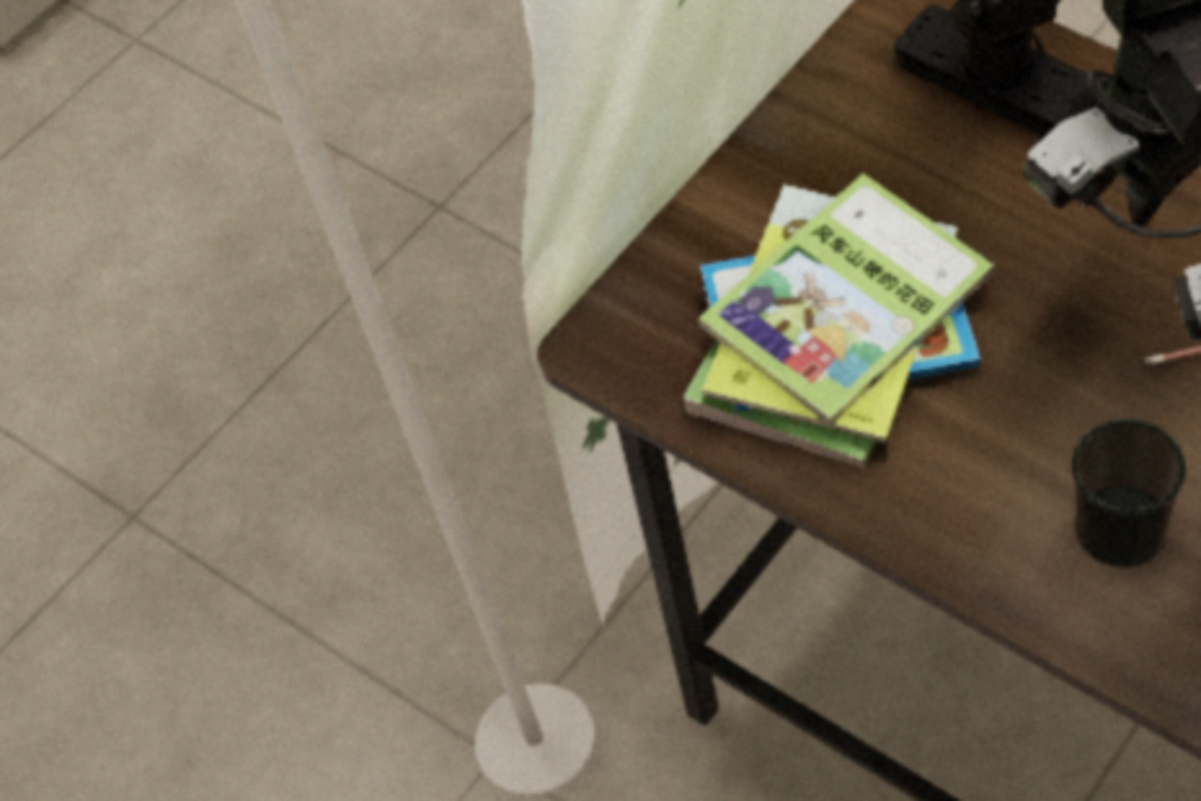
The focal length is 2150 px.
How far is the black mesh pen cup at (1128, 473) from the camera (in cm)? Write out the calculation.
Real span ≈ 12.1 cm
Edge pixels: (1128, 418), (1128, 565)
Span in pixels = 565 − 418 = 147 px
Depth = focal length × real span ÷ span in pixels = 2150 × 12.1 ÷ 147 = 177.0 cm
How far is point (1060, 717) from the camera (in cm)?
249.2
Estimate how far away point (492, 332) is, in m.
2.85
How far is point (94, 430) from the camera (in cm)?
280.0
